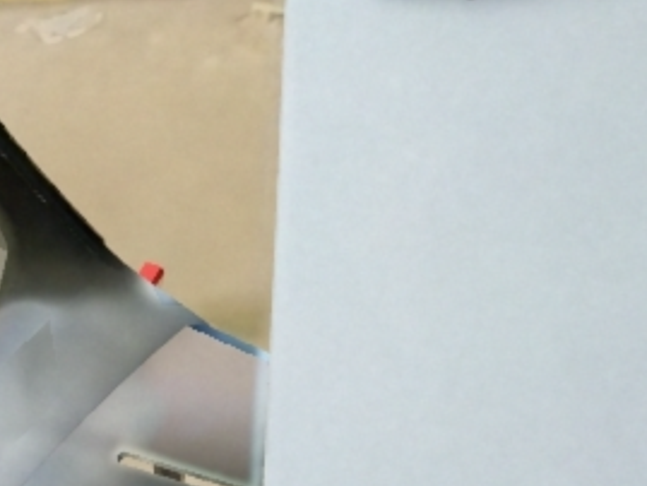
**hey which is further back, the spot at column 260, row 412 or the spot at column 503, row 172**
The spot at column 260, row 412

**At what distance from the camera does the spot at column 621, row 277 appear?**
Around 14.4 inches

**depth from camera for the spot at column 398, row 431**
Around 13.6 inches

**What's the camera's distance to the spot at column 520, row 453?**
Around 13.2 inches

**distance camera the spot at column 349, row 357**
Around 14.3 inches

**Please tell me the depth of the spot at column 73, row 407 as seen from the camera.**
Around 26.4 inches

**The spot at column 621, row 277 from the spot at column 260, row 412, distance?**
Around 13.0 inches

